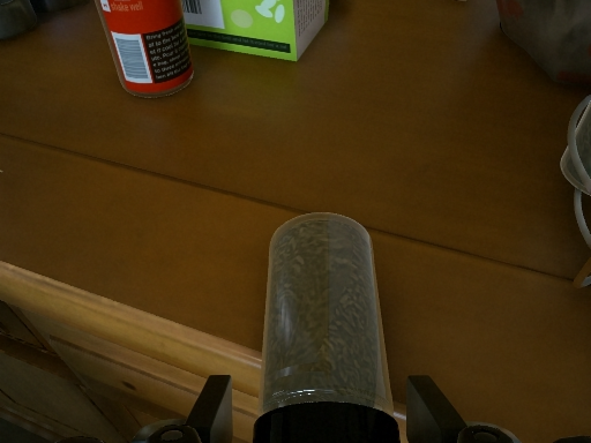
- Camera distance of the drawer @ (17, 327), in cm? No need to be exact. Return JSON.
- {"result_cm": 45}
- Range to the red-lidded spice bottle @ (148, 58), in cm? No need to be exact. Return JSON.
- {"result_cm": 30}
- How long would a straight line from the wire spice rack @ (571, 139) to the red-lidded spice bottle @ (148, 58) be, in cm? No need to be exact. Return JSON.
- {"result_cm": 25}
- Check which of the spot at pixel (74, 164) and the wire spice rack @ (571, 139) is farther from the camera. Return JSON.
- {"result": "spot at pixel (74, 164)"}
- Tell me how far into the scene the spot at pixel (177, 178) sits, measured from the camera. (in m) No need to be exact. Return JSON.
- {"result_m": 0.26}
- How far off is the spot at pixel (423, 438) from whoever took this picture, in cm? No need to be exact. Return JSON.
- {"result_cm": 13}
